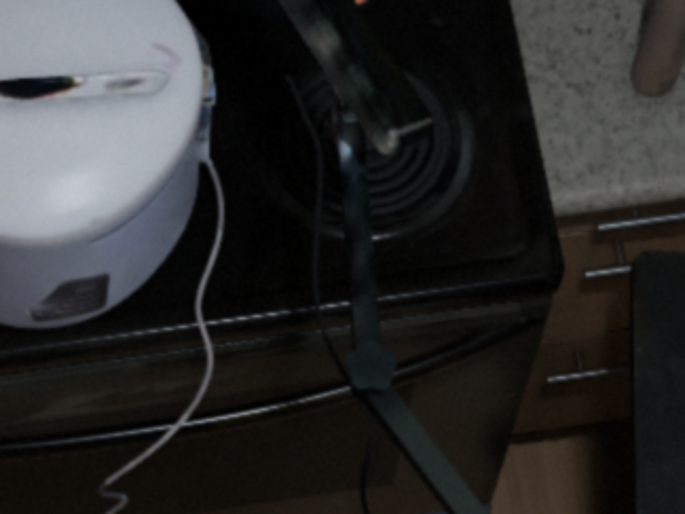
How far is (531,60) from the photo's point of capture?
3051 mm

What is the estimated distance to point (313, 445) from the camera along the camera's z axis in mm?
3240

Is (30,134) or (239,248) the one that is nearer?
(30,134)

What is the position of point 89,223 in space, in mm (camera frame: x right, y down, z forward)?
(-196, -26, 2672)

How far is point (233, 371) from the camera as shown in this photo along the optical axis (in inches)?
118.09

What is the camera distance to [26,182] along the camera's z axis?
266.3 centimetres

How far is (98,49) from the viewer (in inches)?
106.24

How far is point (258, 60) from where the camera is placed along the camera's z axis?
299.1 cm

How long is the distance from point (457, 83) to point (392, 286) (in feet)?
0.658

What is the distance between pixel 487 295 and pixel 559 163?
0.159m

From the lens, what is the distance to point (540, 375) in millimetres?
3536

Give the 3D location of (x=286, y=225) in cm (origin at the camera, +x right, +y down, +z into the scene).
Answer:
(-4.8, -2.7, 293.8)

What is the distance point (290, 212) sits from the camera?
294.1 cm

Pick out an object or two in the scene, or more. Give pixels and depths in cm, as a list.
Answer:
- empty cardboard tube (667, 20): 289.3 cm
- white rice cooker (13, 182): 266.2 cm

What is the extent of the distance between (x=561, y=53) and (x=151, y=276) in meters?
0.428

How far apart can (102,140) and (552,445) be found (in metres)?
1.277

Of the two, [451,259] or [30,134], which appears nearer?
[30,134]

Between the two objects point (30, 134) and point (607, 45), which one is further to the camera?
point (607, 45)
